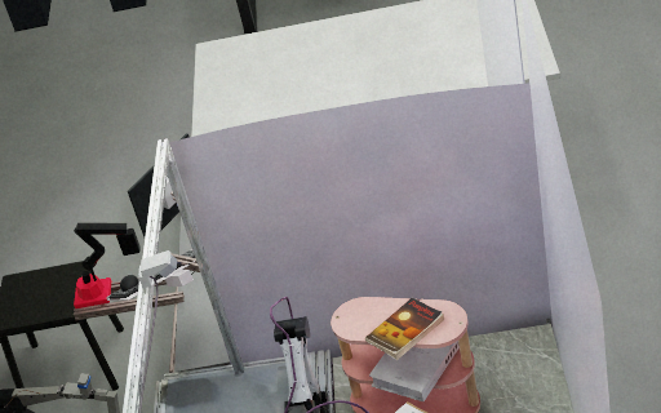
> From this vantage point, how far off is the point at (x=386, y=404)?
13.1ft
> Which of the point at (x=502, y=235) and the point at (x=637, y=380) is at the front, depth-wise?
The point at (x=502, y=235)
> What is the depth value of the book seen at (x=406, y=337)?
12.1ft
> Quick one: depth of the point at (x=358, y=221)?
13.0ft
> Tell me the distance from the camera to the point at (x=322, y=183).
12.8ft
